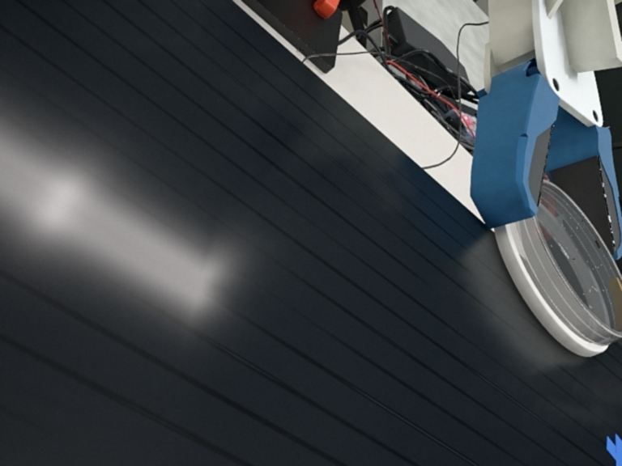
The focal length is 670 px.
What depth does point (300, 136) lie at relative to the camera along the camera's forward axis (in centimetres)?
24.8

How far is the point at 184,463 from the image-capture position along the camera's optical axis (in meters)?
0.15

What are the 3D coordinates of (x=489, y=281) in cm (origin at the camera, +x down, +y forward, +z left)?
(2.2, 30.0, -8.0)

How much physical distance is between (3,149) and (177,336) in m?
0.06

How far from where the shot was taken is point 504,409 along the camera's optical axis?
25.7cm

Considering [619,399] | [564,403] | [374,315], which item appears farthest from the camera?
[619,399]

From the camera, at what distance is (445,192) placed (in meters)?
0.31

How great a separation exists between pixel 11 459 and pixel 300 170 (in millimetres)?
139

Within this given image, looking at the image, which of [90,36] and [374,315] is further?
[374,315]

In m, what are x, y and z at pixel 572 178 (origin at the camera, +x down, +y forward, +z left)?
(-0.031, 0.388, -0.150)

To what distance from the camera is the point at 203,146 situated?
207mm

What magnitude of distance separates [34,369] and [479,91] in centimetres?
28.7

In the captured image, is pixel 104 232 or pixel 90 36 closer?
pixel 104 232

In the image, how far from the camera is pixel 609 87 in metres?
1.40

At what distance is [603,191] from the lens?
1.233ft

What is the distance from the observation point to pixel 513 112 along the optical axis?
1.099 ft

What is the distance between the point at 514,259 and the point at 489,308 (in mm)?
39

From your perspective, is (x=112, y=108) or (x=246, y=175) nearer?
(x=112, y=108)

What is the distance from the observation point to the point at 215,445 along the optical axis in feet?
0.52

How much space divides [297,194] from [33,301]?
106mm

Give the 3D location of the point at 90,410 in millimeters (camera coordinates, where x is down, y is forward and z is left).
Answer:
(37, 141, 46)

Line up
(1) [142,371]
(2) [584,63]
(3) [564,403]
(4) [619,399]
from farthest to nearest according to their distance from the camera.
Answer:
(2) [584,63]
(4) [619,399]
(3) [564,403]
(1) [142,371]

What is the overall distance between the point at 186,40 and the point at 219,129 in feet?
0.12
